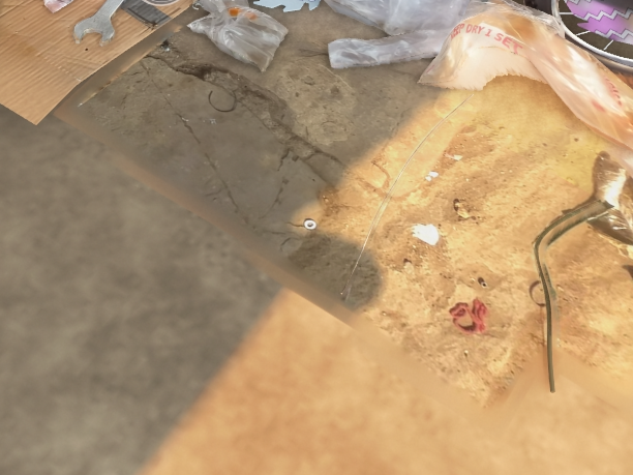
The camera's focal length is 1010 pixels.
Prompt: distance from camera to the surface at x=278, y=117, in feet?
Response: 5.7

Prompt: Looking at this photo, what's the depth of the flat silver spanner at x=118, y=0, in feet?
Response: 6.0

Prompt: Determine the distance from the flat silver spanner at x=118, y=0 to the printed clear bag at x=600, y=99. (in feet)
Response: 2.9

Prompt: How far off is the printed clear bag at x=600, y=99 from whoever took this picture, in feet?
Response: 5.9

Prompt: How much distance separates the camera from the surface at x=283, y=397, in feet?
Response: 4.8

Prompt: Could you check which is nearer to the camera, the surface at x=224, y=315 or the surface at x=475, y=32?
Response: surface at x=224, y=315

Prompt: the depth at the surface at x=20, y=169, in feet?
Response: 5.4

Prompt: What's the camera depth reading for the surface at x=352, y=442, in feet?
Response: 4.7

